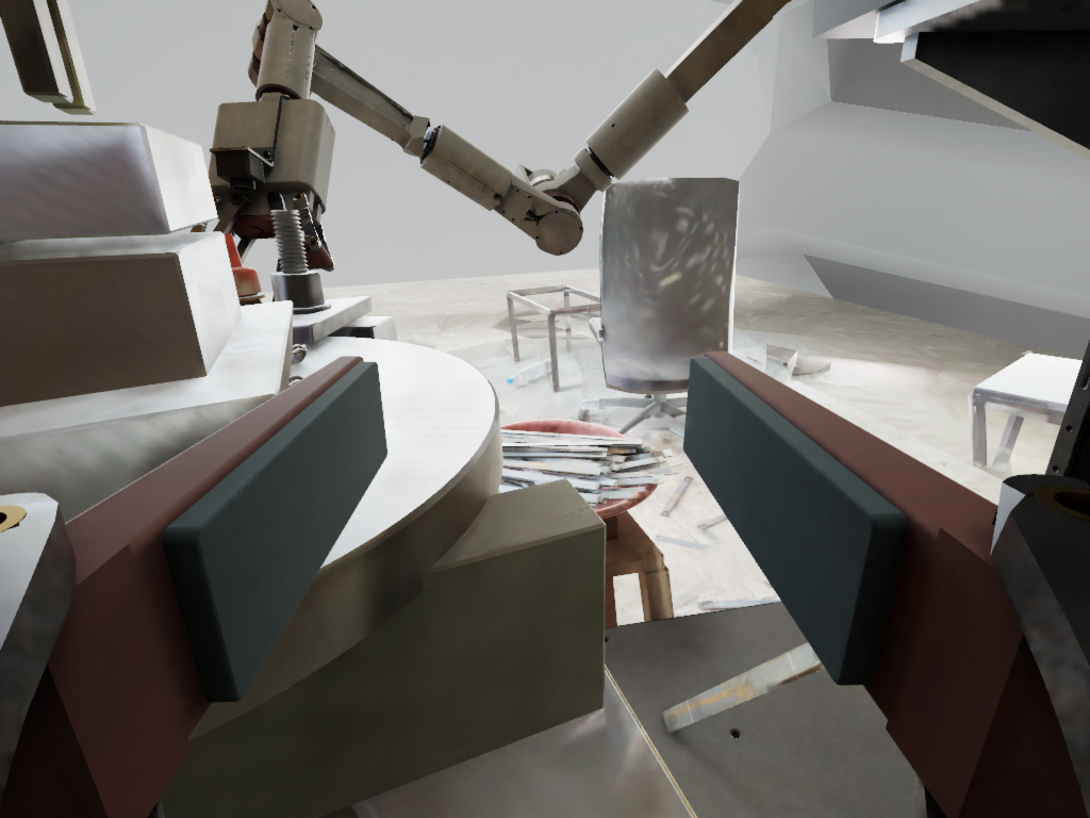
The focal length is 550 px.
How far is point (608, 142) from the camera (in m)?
0.669
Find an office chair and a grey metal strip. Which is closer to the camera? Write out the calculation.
Office chair: pixel (676, 297), depth ≈ 168.9 cm
Grey metal strip: pixel (709, 704), depth ≈ 55.6 cm
Depths: 55.6 < 168.9
Closer: grey metal strip
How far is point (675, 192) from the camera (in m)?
1.358
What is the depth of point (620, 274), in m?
1.640
